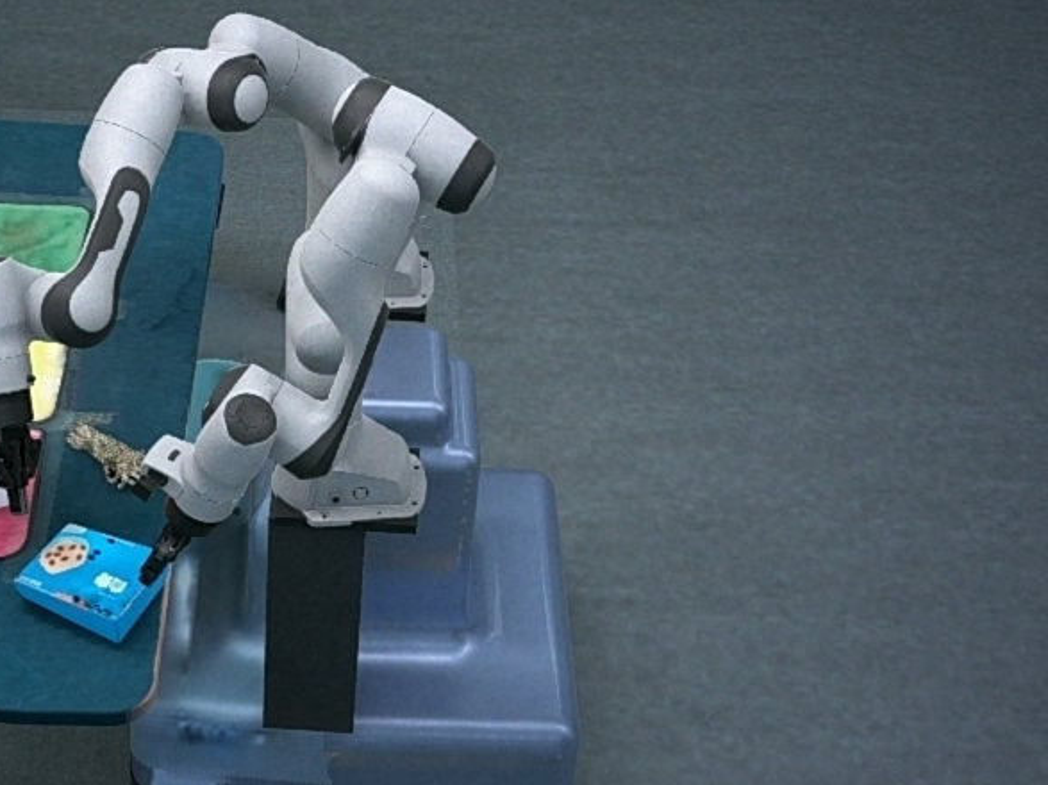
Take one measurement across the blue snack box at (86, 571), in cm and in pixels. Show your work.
Real size ≈ 16.3 cm
Edge pixels: (42, 550), (147, 602)
Apparent size = √((147 − 42)² + (602 − 550)²) = 117 px
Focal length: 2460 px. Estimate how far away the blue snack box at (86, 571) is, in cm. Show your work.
Distance from the camera = focal length × real size / apparent size = 2460 × 16.3 / 117 = 342.7 cm
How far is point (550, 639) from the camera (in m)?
3.981
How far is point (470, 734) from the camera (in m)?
3.826
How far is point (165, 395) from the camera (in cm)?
372.5
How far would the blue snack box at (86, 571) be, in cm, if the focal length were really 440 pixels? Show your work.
Distance from the camera = focal length × real size / apparent size = 440 × 16.3 / 117 = 61.3 cm
